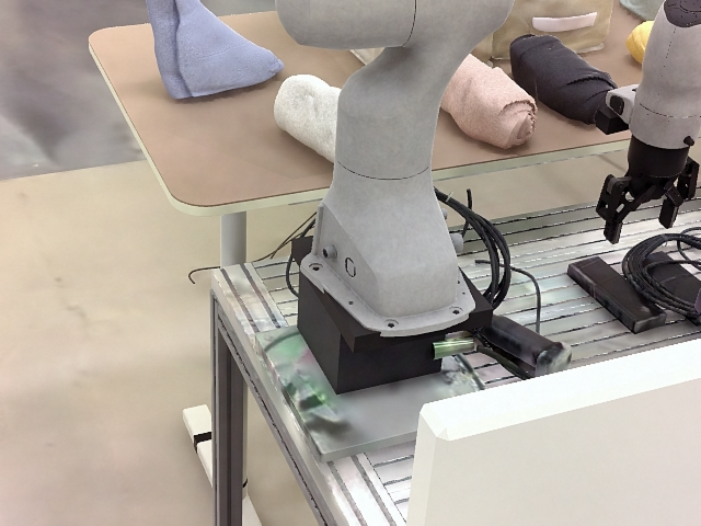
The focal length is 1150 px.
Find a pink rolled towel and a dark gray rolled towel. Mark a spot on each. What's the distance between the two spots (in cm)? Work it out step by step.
Pink rolled towel: pixel (497, 122), depth ~ 163.0 cm
Dark gray rolled towel: pixel (582, 87), depth ~ 171.5 cm
Gap across the image ~ 15.1 cm
Depth gap = 171.5 - 163.0 = 8.5 cm
Straight-line distance = sqrt(gap across the image**2 + depth gap**2) = sqrt(15.1**2 + 8.5**2) = 17.3 cm
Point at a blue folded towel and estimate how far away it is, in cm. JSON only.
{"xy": [188, 50], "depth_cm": 168.4}
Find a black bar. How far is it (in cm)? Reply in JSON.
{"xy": [598, 277], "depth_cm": 162.7}
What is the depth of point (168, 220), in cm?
311.3
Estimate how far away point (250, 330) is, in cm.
151.0
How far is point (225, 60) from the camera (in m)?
1.72
